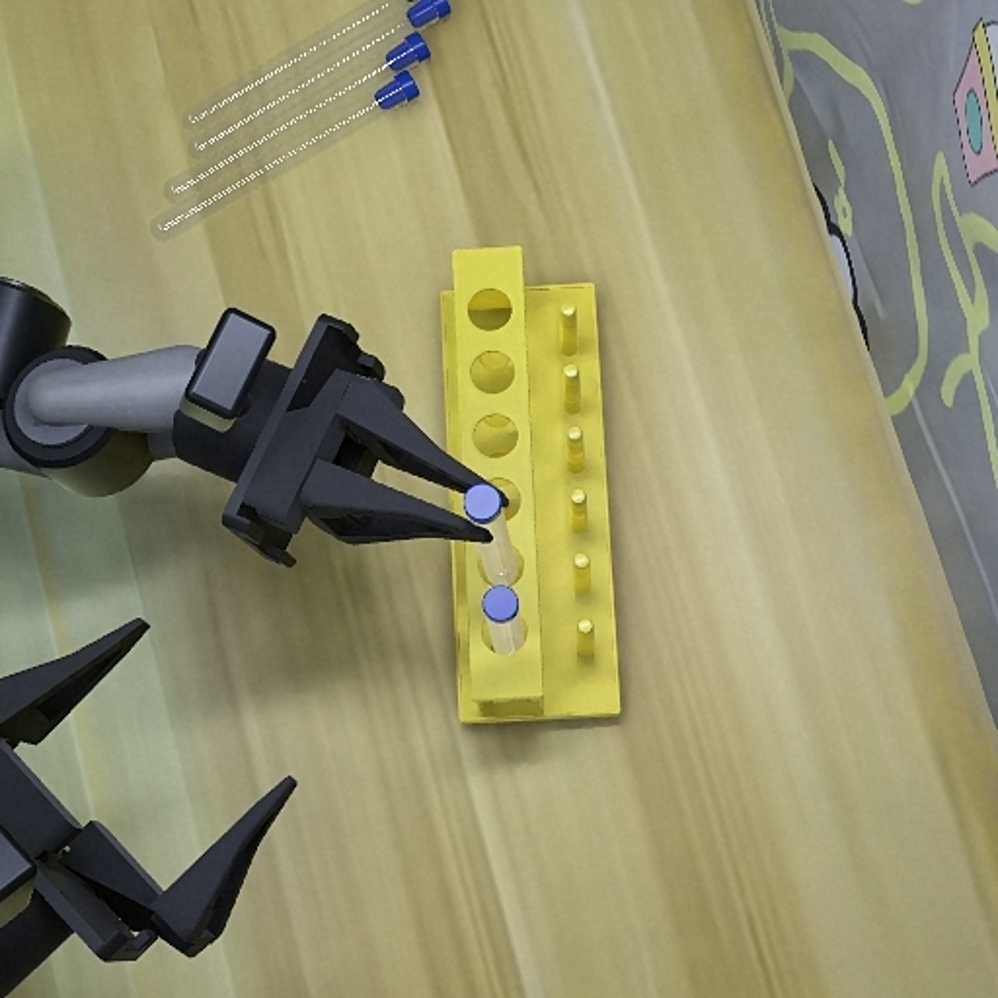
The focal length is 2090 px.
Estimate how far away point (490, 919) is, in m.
1.05
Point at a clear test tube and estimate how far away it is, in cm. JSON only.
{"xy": [273, 170], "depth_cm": 112.2}
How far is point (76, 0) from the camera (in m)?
1.16
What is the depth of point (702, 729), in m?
1.06
